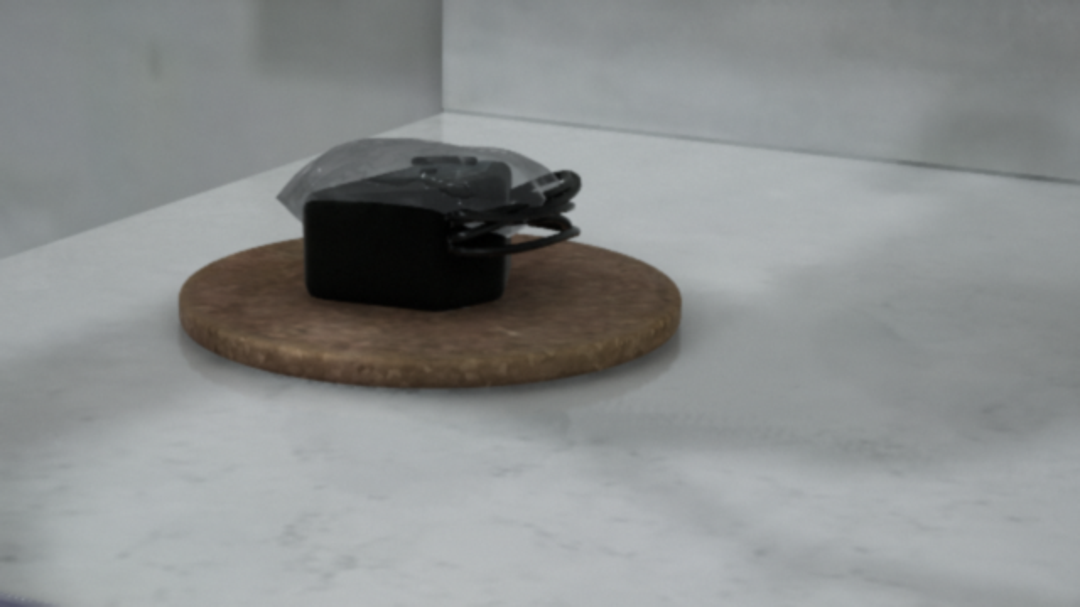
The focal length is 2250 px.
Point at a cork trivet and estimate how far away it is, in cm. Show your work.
Pixel: (589, 300)
Edge pixels: (179, 311), (681, 317)
Size in the image = sqrt((681 - 179)^2 + (317 - 311)^2) = 502 px
Real size ≈ 17.8 cm
Depth = focal length * real size / size in the image = 2250 * 17.8 / 502 = 79.8 cm
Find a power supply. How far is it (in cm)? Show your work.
Pixel: (385, 247)
Edge pixels: (288, 210), (561, 241)
Size in the image = sqrt((561 - 288)^2 + (241 - 210)^2) = 275 px
Real size ≈ 10.0 cm
Depth = focal length * real size / size in the image = 2250 * 10.0 / 275 = 81.8 cm
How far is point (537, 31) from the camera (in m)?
1.188
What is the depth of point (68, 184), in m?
1.373
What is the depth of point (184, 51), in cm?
131.1
